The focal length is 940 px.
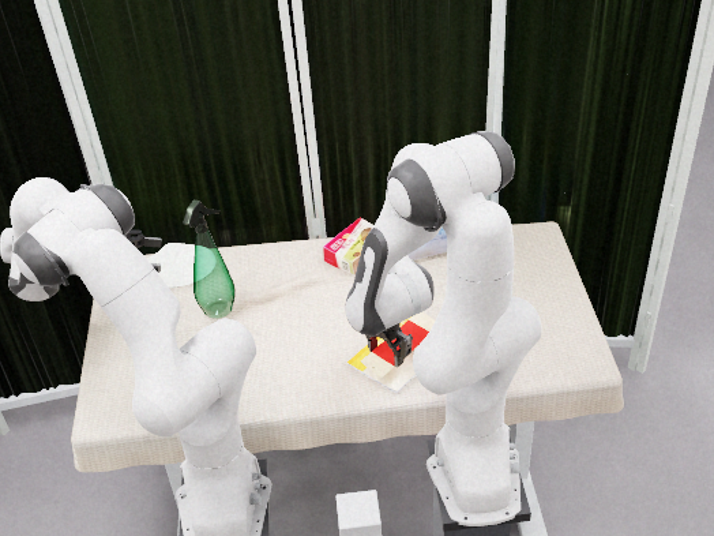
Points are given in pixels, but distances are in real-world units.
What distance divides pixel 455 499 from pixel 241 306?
0.767 metres

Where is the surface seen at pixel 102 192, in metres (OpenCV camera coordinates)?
(-0.442, -0.130, 1.651)

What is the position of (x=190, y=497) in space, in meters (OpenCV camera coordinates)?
(-0.312, 0.428, 1.763)

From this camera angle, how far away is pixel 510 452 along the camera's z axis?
74.33 inches

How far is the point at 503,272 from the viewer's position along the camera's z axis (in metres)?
1.505

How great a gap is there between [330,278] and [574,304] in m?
0.601

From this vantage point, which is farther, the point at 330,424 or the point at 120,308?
the point at 330,424

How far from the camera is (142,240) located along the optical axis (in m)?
2.180

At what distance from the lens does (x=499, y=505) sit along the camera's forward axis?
177.6cm

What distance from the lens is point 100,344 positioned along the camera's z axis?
222.5 centimetres

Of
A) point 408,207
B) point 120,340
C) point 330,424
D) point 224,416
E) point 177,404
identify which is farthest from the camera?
point 120,340

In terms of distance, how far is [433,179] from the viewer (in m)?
1.458

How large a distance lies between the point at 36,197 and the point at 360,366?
803 mm

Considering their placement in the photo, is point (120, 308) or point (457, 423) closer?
point (120, 308)

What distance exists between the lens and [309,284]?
7.696 feet

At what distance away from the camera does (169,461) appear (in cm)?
205.3

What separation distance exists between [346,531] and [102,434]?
593mm
